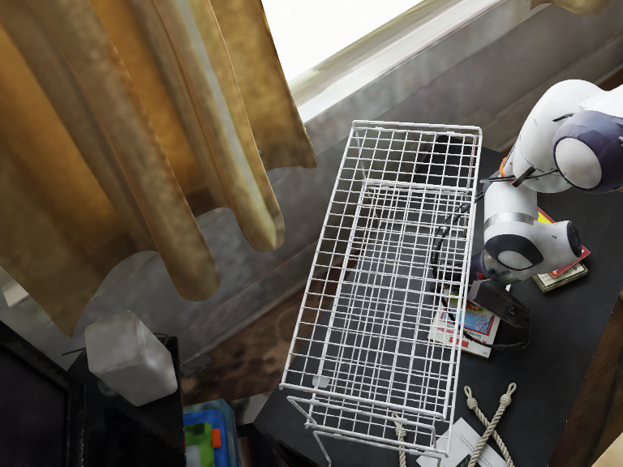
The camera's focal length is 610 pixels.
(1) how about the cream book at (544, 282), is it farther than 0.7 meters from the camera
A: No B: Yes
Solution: B: Yes
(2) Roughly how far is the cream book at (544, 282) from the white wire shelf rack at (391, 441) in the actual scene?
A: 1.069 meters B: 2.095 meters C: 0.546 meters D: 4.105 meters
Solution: C: 0.546 meters
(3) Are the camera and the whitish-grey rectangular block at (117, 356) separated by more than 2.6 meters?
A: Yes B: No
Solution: B: No
